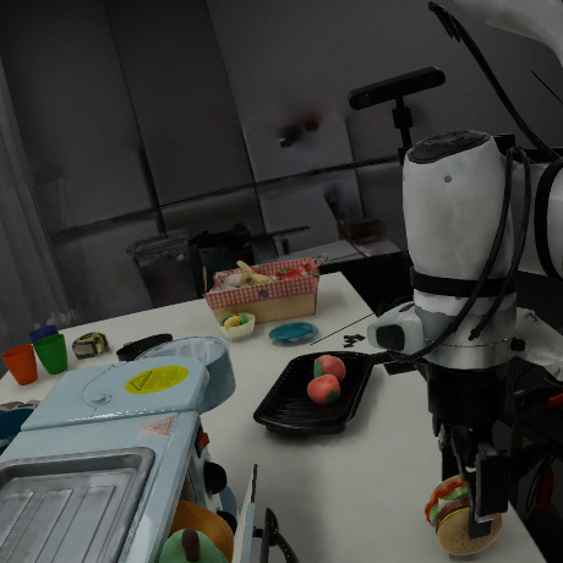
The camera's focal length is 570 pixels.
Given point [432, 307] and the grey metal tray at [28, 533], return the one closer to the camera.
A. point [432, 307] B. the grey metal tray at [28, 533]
B

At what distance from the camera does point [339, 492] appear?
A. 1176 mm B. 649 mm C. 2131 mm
B

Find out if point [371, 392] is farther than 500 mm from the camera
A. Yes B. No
A

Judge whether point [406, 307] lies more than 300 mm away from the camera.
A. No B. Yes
B

